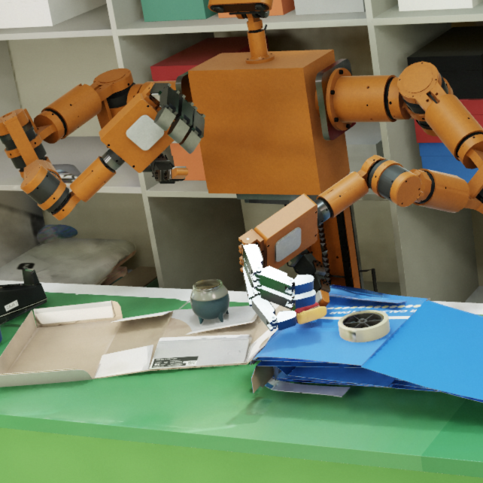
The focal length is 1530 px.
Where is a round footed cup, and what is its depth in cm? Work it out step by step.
Location: (215, 293)
Edge pixels: (190, 301), (229, 301)
Apparent size = 229 - 190 = 39 px
Actual size: about 8.1 cm
Distance from the camera = focal length * actual size / apparent size = 1530 * 8.1 / 39 = 317.8 cm
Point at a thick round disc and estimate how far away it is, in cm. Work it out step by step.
Location: (378, 320)
Edge pixels: (338, 329), (388, 322)
Apparent size = sqrt((388 - 338)^2 + (329 - 322)^2) = 50 px
Actual size: about 9.1 cm
Distance from the camera = focal length * actual size / apparent size = 1530 * 9.1 / 50 = 278.5 cm
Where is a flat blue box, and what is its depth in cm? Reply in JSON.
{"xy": [463, 367], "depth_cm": 266.2}
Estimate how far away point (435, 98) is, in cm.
323.2
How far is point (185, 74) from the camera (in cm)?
351.4
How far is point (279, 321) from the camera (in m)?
2.75
